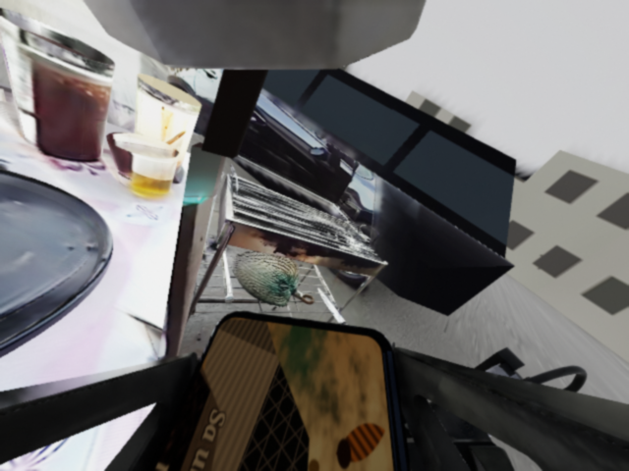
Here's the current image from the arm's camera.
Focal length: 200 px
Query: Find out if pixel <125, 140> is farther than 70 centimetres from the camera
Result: No
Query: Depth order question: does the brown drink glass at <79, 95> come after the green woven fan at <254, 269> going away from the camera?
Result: No
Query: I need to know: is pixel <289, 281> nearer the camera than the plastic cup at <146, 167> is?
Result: No
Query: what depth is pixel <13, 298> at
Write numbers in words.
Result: Sixteen centimetres
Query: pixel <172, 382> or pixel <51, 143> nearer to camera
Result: Pixel <172, 382>
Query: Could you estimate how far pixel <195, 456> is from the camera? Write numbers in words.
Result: Six centimetres
